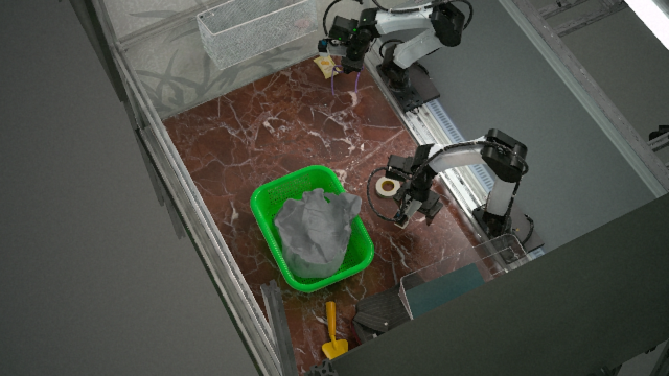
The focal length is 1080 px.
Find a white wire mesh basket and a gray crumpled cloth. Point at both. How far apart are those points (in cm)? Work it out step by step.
White wire mesh basket: at (210, 47), depth ≈ 323.7 cm
Gray crumpled cloth: at (312, 224), depth ≈ 315.3 cm
Gap across the image ≈ 60.8 cm
Depth gap = 323.7 - 315.3 = 8.4 cm
Straight-line distance = sqrt(gap across the image^2 + depth gap^2) = sqrt(60.8^2 + 8.4^2) = 61.4 cm
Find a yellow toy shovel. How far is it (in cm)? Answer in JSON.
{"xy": [335, 345], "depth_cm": 298.4}
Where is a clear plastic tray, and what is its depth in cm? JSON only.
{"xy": [496, 257], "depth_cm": 273.3}
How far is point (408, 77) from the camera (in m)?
3.382
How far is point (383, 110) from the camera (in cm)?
341.4
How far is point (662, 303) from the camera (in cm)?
273.0
